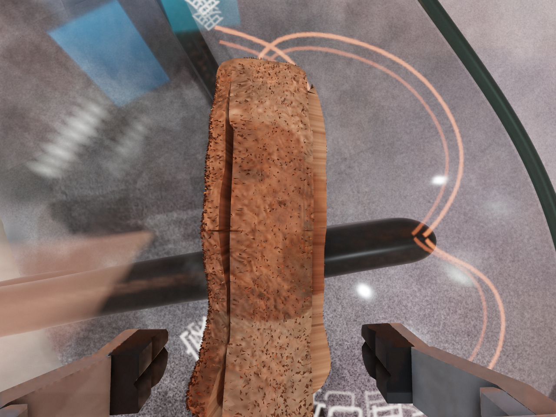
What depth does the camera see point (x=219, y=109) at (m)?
Roughly 0.099 metres from the viewpoint.
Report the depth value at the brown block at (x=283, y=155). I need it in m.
Roughly 0.091 metres from the viewpoint.
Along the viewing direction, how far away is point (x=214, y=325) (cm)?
Maybe 9.5 centimetres.
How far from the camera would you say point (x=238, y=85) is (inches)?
Around 3.9 inches.
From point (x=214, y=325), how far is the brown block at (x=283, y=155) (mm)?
The distance is about 87 millimetres.
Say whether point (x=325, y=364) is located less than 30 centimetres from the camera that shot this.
Yes.
